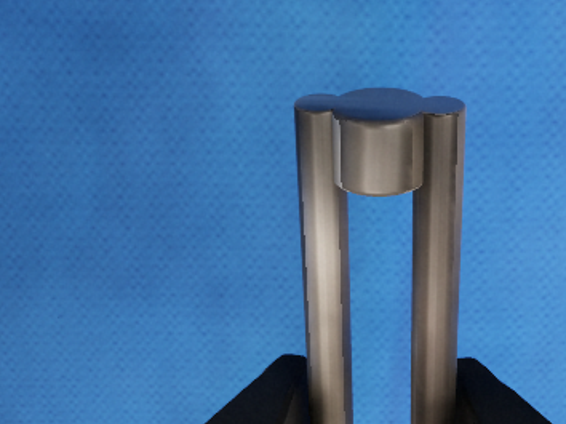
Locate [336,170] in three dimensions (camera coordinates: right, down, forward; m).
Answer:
(0.006, -0.004, 0.111)

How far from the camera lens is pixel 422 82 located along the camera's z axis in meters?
0.172

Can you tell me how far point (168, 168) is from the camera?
181 mm

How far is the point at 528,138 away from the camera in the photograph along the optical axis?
0.175 metres

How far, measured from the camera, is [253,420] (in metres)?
0.118

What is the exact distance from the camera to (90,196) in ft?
0.602

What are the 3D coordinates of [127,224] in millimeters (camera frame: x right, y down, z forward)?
(-27, 2, 186)

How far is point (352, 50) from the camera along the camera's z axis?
0.170 meters

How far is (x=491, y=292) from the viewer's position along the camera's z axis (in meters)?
0.188

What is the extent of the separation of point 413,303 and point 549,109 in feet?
0.220

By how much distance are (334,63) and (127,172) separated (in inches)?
1.56

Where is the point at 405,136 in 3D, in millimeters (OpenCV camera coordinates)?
(12, -7, 107)

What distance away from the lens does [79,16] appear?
0.559ft

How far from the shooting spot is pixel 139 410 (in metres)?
0.203
